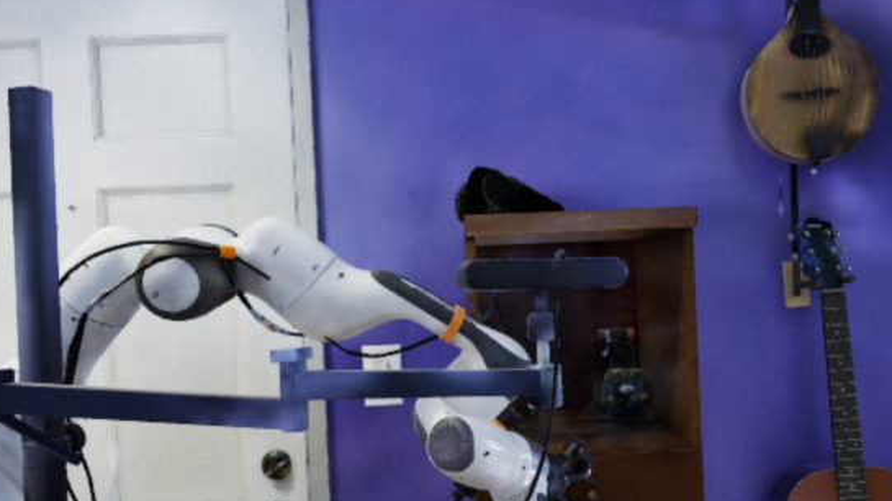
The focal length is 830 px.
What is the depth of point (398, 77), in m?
1.726
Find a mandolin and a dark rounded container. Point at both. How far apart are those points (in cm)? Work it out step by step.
Mandolin: at (837, 79), depth ≈ 162.5 cm
Dark rounded container: at (627, 400), depth ≈ 154.6 cm
Gap across the image ≈ 75.1 cm
Depth gap = 162.5 - 154.6 = 7.9 cm
Straight-line distance = √(gap across the image² + depth gap²) = √(75.1² + 7.9²) = 75.5 cm
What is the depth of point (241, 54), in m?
1.710
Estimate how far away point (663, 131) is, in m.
1.749
